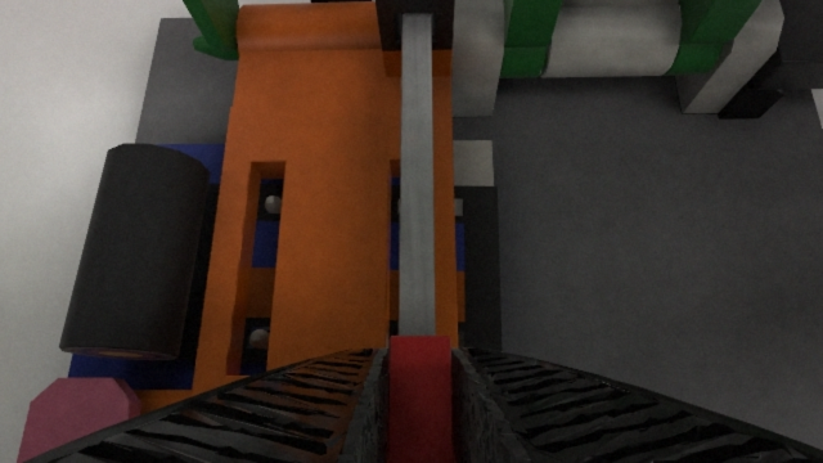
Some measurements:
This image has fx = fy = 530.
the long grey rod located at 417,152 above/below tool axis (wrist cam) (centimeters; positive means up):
3.4
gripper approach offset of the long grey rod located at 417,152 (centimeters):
3.8
